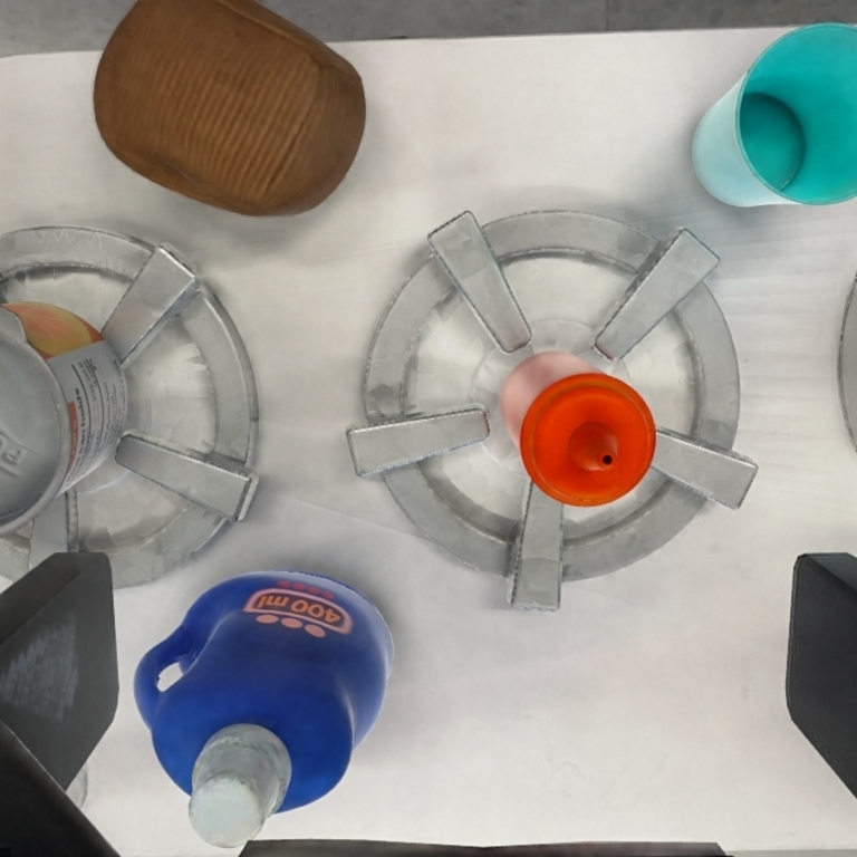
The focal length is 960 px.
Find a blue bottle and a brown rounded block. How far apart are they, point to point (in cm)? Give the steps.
Blue bottle: at (227, 654), depth ≈ 27.4 cm
Brown rounded block: at (231, 113), depth ≈ 26.0 cm
Gap across the image ≈ 15.1 cm
Depth gap = 27.4 - 26.0 = 1.4 cm
Distance = sqrt(gap across the image^2 + depth gap^2) = sqrt(15.1^2 + 1.4^2) = 15.2 cm
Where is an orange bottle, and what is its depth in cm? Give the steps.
Location: (580, 425)
Edges: (519, 453), (641, 396)
Size in pixels = sqrt((641 - 519)^2 + (453 - 396)^2) = 135 px
Actual size ≈ 3.4 cm
Distance from the camera = focal length * actual size / size in pixels = 960 * 3.4 / 135 = 24.2 cm
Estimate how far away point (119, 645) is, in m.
0.36
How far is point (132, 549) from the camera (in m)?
0.34
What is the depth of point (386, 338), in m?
0.33
